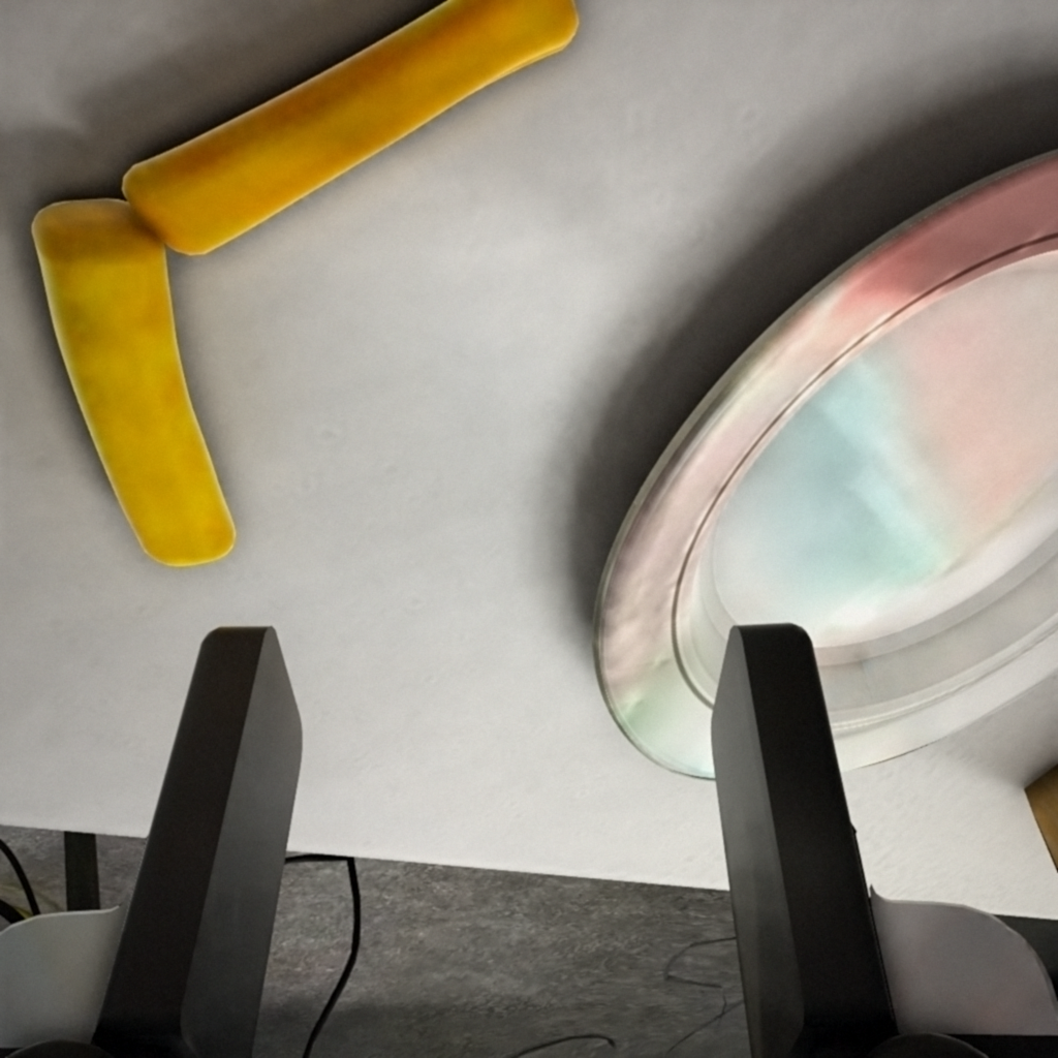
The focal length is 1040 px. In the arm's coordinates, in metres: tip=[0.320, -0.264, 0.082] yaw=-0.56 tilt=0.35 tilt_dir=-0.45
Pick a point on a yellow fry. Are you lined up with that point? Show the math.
Yellow fry: pixel (116, 309)
Going straight down, the gripper lands at: (366, 347)
Gap right in the image: about -0.030 m
Gap up in the image: about 0.021 m
Image right, in the arm's axes = (cos(yaw), sin(yaw)) = (cos(-0.56), sin(-0.56)) = (0.847, -0.531)
Image up, in the arm's axes = (-sin(yaw), cos(yaw)) = (0.531, 0.847)
Move = gap right * image right + gap up * image up = -0.030 * (0.847, -0.531) + 0.021 * (0.531, 0.847) = (-0.014, 0.034) m
Goal = tip + move = (0.320, -0.264) + (-0.014, 0.034) = (0.306, -0.230) m
Distance to move = sqrt((-0.014)^2 + 0.034^2) = 0.037 m
Lined up (within 0.02 m)? 0.037 >= 0.02, so no
